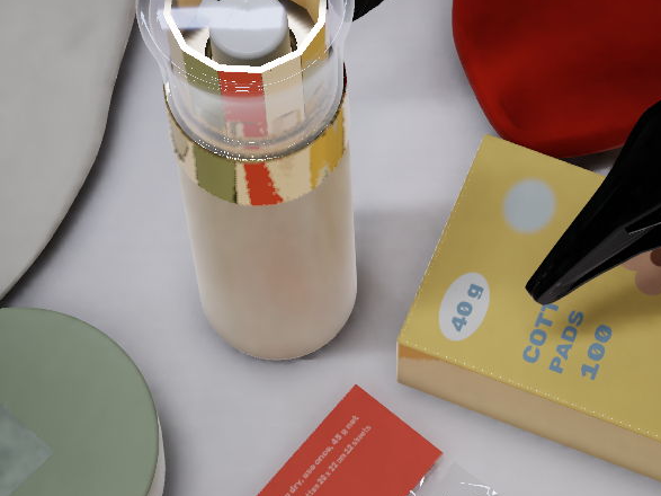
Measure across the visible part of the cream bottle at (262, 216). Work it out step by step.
Physical span ≈ 4.1 cm
Edges: (188, 225), (352, 206)
Span in pixels = √((352 − 188)² + (225 − 206)²) = 165 px
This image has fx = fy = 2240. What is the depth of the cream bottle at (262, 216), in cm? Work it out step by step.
Distance = focal length × physical span ÷ span in pixels = 2240 × 4.1 ÷ 165 = 55.7 cm
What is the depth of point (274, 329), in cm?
58.9
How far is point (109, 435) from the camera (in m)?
0.572
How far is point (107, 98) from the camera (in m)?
0.629
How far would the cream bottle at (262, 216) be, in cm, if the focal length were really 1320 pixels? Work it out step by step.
Distance = focal length × physical span ÷ span in pixels = 1320 × 4.1 ÷ 165 = 32.8 cm
